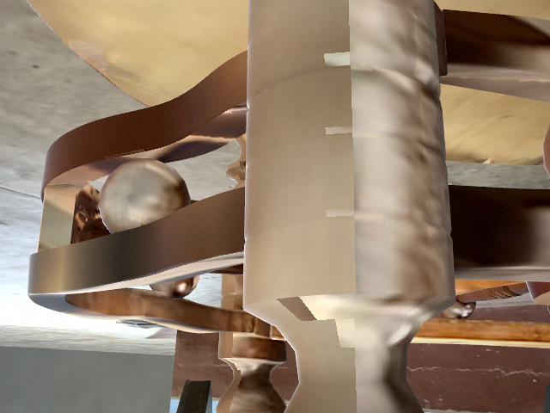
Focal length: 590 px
Looking at this photo, what's the depth of the spot at pixel (451, 61)? Answer in cm. A rough figure will do. 21 centimeters
Which is at a greater distance from the camera, the spot at pixel (329, 54) or the spot at pixel (170, 208)? the spot at pixel (170, 208)
Looking at this photo, would you say the spot at pixel (97, 58) is nearer to the camera than the spot at pixel (339, 160)? nope
how far between the spot at pixel (97, 58) and the spot at pixel (327, 217)
Answer in cm. A rough figure will do. 49 centimeters
Is the spot at pixel (356, 86) out past 30 centimeters from the camera? nope
Could you estimate how far the spot at pixel (327, 217) is from the camera? Answer in cm. A rough figure will do. 15 centimeters
